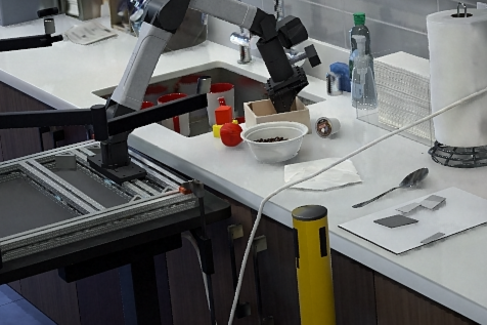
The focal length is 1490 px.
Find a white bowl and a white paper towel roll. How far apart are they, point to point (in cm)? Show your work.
White bowl: pixel (248, 134), depth ~ 345.7 cm
White paper towel roll: pixel (475, 52), depth ~ 321.6 cm
Gap across the image ~ 53.3 cm
Depth gap = 345.7 - 321.6 = 24.1 cm
Distance = sqrt(gap across the image**2 + depth gap**2) = sqrt(53.3**2 + 24.1**2) = 58.5 cm
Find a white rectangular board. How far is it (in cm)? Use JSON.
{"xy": [394, 230], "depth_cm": 294.5}
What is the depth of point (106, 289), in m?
4.070
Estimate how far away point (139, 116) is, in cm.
297.6
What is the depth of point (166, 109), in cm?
301.4
